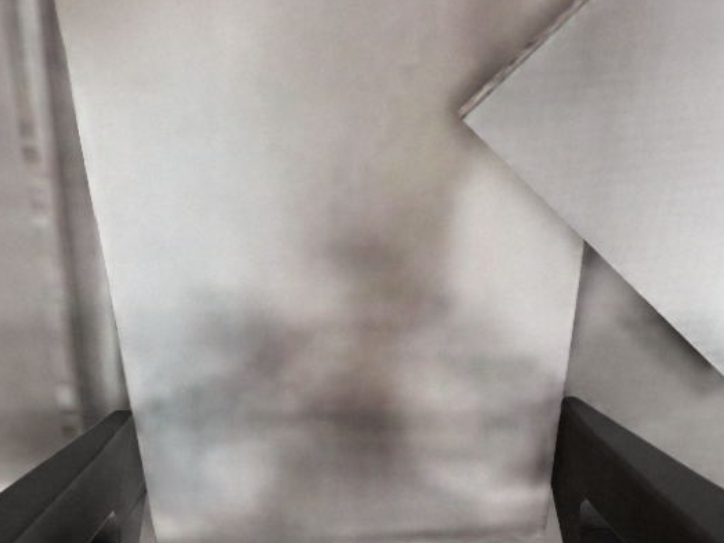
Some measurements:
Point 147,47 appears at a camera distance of 85 mm.
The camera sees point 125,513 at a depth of 106 mm.
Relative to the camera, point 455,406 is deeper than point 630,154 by 20 mm.
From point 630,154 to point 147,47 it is 55 mm.
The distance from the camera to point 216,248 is 97 mm.
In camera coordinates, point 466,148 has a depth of 92 mm.
